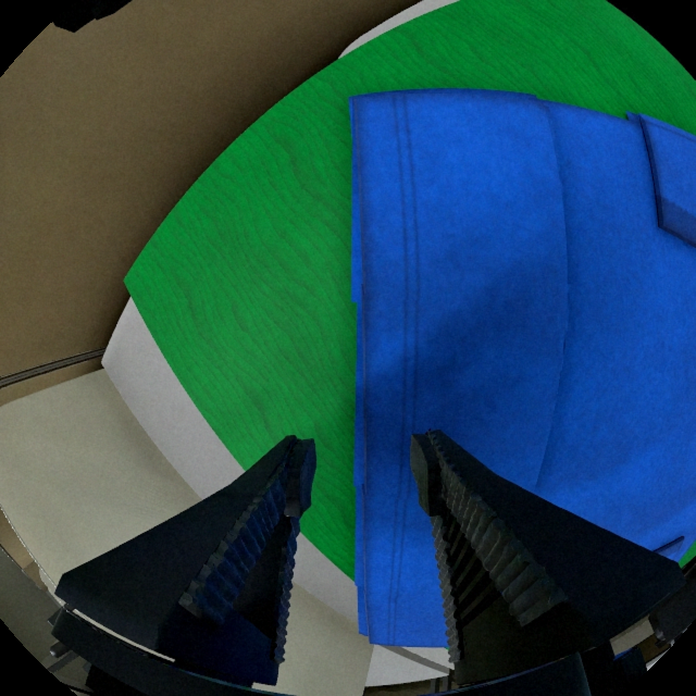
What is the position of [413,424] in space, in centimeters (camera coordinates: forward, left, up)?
(10.6, -2.4, -2.8)

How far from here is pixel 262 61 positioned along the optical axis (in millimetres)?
165

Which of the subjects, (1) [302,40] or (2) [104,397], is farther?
(2) [104,397]

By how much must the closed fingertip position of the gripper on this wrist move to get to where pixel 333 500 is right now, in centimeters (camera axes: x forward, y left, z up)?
(4.2, 1.2, -4.1)

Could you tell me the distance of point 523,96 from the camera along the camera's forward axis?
0.078 m

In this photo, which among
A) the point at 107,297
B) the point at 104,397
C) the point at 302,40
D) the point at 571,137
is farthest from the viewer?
the point at 104,397

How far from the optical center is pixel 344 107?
9.9cm

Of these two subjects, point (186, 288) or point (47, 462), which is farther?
point (47, 462)

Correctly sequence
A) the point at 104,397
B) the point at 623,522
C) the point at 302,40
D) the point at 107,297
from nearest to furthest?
1. the point at 623,522
2. the point at 302,40
3. the point at 107,297
4. the point at 104,397

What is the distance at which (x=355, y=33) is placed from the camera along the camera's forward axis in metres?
0.183

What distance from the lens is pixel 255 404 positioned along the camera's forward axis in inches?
5.29

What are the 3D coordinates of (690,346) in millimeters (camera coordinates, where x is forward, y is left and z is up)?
(78, -163, 1)

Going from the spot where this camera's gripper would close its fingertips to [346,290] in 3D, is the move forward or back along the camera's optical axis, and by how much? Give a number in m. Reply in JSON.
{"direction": "forward", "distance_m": 0.020}

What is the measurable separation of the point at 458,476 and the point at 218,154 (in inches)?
12.51

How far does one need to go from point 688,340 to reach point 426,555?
0.165 meters

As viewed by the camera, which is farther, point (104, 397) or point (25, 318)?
point (104, 397)

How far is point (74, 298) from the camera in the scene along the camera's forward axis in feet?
0.716

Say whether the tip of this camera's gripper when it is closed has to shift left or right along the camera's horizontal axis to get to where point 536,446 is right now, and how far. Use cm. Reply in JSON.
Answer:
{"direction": "right", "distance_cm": 6.8}

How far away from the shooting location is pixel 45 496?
0.157 meters

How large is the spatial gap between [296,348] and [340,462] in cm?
5.5

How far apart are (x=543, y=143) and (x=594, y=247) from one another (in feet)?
0.144

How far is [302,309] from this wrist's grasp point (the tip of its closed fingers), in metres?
0.060

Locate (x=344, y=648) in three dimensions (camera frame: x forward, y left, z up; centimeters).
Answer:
(26.2, 0.5, -40.0)

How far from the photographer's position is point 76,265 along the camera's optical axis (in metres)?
0.194

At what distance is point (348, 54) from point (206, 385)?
6.83 inches

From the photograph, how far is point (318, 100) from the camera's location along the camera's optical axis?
0.329 feet

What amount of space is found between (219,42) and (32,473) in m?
0.400
